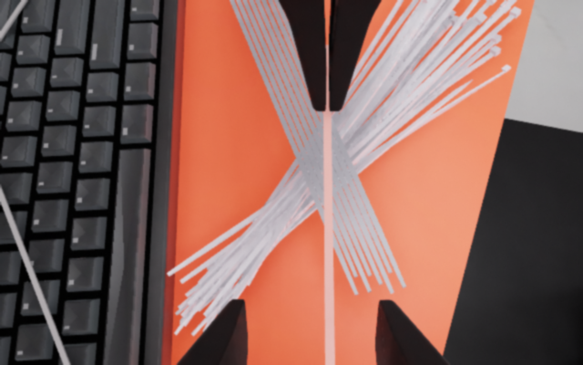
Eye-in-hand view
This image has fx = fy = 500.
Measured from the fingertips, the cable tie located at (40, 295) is 15.2 cm away.
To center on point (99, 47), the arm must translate left.
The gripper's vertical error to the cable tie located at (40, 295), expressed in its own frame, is 6.5 cm down.
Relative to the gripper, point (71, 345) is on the left.
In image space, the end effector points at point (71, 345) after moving down.
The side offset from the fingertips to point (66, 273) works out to 10.7 cm to the left.
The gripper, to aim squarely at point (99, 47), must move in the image up.
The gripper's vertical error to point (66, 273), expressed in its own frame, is 6.4 cm down.
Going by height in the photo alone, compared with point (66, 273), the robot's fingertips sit lower.
